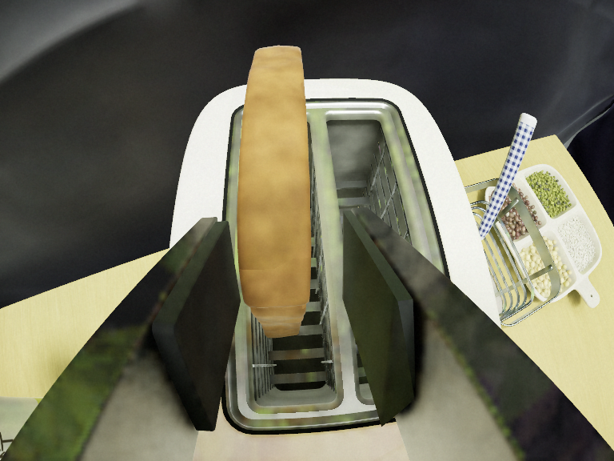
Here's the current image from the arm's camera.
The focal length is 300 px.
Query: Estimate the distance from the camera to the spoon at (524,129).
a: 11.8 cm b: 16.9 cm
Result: b: 16.9 cm
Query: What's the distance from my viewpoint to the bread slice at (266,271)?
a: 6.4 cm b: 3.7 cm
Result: a: 6.4 cm
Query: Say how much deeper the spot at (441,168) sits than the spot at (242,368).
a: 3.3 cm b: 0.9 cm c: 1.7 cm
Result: a: 3.3 cm
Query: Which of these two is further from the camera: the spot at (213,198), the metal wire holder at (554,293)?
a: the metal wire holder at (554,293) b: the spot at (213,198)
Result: a: the metal wire holder at (554,293)
